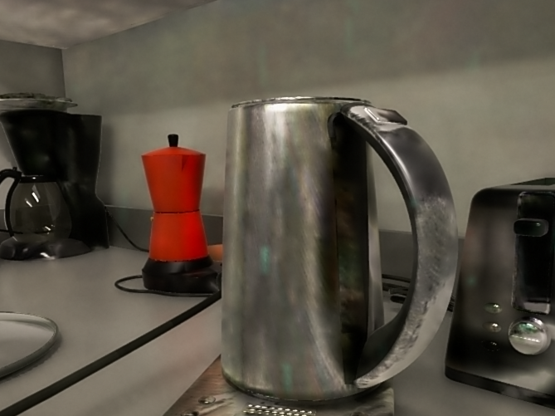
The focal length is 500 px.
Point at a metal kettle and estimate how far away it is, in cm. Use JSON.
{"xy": [293, 261], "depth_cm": 36.1}
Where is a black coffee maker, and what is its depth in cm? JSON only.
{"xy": [53, 152], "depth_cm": 110.0}
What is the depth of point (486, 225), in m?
0.42
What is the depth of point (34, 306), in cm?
72.5
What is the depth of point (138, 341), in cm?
42.7
